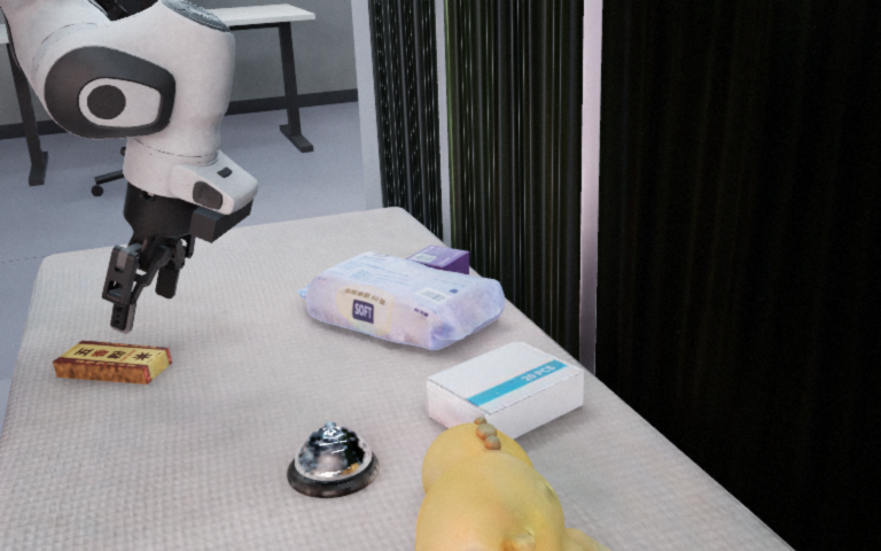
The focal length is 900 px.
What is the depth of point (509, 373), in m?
0.890
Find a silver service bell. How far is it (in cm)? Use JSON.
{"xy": [319, 472], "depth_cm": 78.1}
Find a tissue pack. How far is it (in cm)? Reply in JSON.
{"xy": [451, 299], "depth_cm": 102.7}
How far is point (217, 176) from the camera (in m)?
0.891
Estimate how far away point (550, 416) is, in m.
0.878
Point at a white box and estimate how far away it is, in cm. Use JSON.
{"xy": [537, 381], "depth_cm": 87.3}
